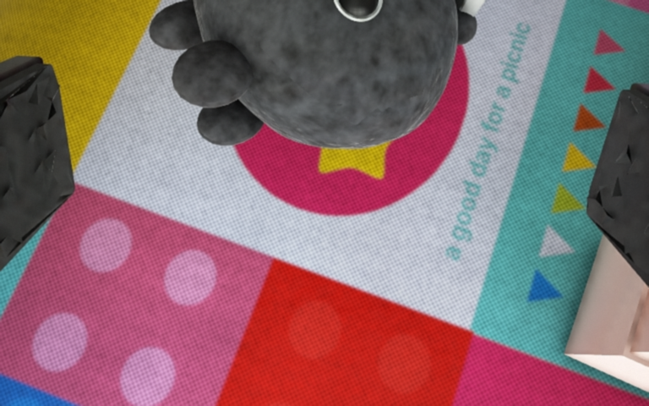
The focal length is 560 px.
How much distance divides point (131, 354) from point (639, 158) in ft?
0.720

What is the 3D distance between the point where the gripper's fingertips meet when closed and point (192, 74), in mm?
52

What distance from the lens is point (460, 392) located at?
0.240 metres

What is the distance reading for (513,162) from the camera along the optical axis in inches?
10.52

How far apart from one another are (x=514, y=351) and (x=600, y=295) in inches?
1.71

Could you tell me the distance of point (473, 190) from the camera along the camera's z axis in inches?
10.36

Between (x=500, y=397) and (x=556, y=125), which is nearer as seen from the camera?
(x=500, y=397)

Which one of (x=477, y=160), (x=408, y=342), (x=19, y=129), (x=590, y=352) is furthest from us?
(x=477, y=160)

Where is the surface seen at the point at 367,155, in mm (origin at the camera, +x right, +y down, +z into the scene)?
(20, -23, 266)

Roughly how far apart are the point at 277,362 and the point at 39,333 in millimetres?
105

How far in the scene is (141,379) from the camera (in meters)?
0.240

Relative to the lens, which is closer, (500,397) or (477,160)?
(500,397)

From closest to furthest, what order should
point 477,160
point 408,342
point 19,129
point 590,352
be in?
point 19,129 < point 590,352 < point 408,342 < point 477,160

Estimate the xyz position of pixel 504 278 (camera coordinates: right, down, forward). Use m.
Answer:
(0.082, 0.034, 0.253)

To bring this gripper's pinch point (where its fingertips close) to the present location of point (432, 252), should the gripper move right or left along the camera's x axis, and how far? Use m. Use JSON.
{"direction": "right", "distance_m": 0.048}

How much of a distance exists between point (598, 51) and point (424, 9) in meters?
0.199

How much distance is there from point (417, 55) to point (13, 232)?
0.297 feet

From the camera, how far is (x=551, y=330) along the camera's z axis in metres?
0.248

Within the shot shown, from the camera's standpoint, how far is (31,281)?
249 millimetres

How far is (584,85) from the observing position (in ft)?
0.916

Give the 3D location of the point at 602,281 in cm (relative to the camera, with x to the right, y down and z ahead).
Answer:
(12.0, 3.4, 23.9)

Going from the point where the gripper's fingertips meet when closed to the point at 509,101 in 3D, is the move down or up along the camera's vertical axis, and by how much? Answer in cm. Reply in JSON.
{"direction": "up", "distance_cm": 4.0}

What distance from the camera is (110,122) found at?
26.8 centimetres

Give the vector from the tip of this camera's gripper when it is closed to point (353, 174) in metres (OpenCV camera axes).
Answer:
(0.012, -0.003, 0.172)

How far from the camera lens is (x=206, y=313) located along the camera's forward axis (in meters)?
0.247
